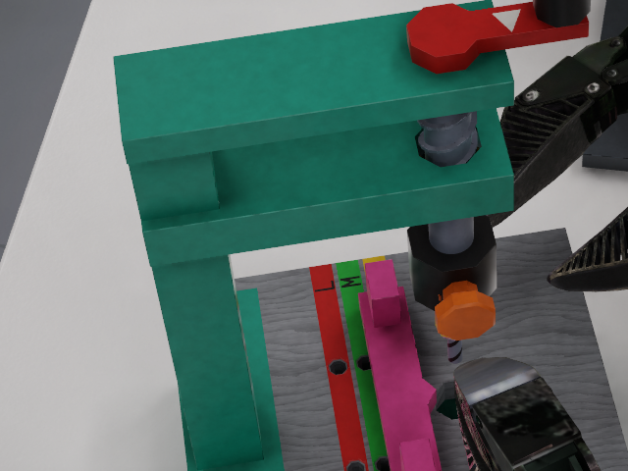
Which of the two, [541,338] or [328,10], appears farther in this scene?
[328,10]

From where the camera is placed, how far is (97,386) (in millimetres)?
940

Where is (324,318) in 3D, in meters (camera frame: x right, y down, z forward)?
(0.004, 0.036, 0.879)

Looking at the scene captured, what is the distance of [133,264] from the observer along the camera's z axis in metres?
0.983

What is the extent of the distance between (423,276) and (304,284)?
0.137m

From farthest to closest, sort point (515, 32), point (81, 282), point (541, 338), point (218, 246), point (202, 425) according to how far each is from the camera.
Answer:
point (81, 282), point (541, 338), point (202, 425), point (218, 246), point (515, 32)

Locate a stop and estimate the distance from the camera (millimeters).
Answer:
(418, 449), 797 millimeters

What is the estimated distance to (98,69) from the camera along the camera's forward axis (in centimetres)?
106.8

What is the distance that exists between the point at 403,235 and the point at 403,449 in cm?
20.3

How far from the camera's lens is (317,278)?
0.893 m

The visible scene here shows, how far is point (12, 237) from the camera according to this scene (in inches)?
39.36

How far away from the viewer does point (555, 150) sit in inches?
32.37

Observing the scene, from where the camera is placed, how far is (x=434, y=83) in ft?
2.207

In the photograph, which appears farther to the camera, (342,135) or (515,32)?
(342,135)

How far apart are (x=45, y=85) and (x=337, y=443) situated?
137.6cm

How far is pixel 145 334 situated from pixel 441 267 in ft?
0.795

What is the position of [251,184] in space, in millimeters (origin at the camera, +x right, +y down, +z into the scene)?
(-22, -18, 714)

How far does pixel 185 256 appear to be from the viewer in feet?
2.356
